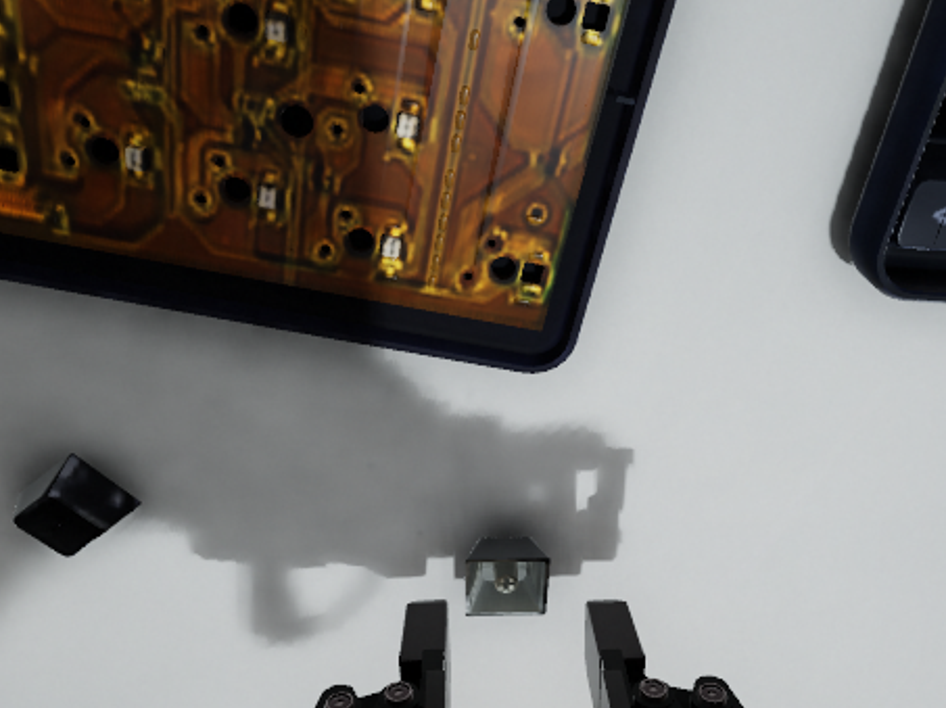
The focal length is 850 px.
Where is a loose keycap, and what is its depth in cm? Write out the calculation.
Position in the image: (525, 564)
Opposite edges: (466, 576), (549, 576)
Apparent size = 549 - 466 = 83 px
Real size ≈ 1.8 cm
Distance from the camera = focal length × real size / apparent size = 850 × 1.8 / 83 = 18.4 cm
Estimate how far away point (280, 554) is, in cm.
19.2
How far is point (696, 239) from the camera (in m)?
0.153
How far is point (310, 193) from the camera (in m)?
0.126
